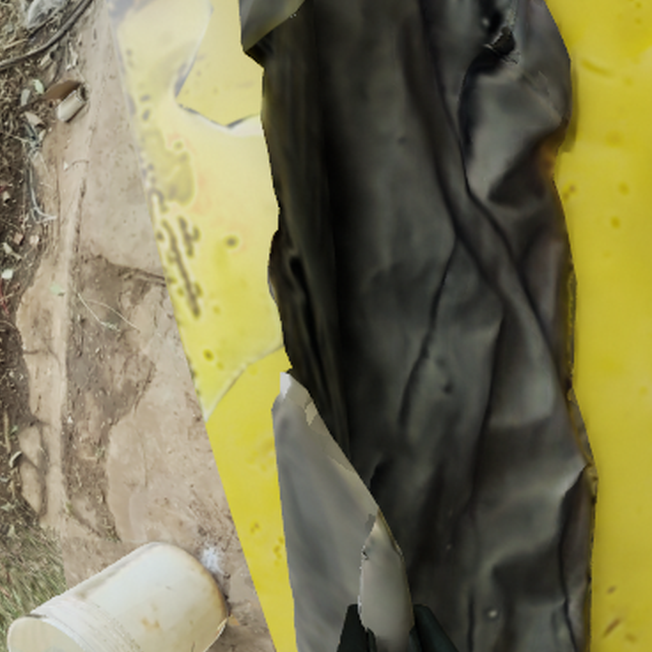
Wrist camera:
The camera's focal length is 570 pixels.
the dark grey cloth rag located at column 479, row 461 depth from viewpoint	17.2 centimeters
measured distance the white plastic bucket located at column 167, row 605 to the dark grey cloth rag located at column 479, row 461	103.3 centimeters
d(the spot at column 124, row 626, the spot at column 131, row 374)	53.3 centimeters
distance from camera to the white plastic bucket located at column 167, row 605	99.5 centimeters
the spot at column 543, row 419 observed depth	16.4 centimeters
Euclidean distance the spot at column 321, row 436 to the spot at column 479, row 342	7.2 centimeters
